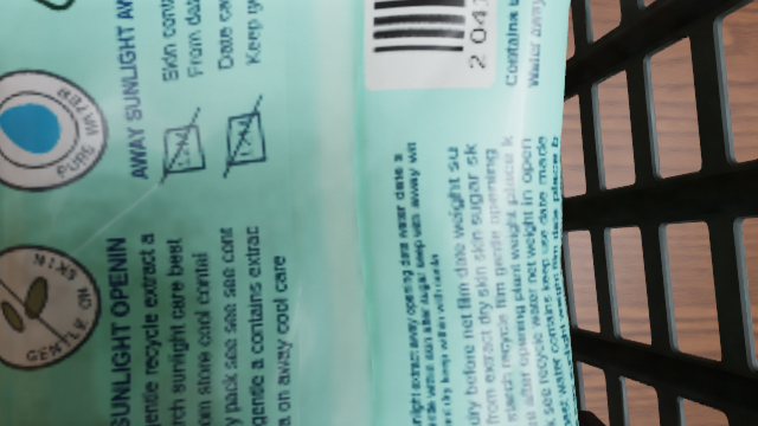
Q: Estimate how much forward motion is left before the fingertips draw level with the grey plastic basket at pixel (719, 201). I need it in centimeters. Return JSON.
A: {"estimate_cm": 3.2}
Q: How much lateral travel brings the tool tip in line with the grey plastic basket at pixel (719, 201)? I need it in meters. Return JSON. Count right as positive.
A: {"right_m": 0.068}
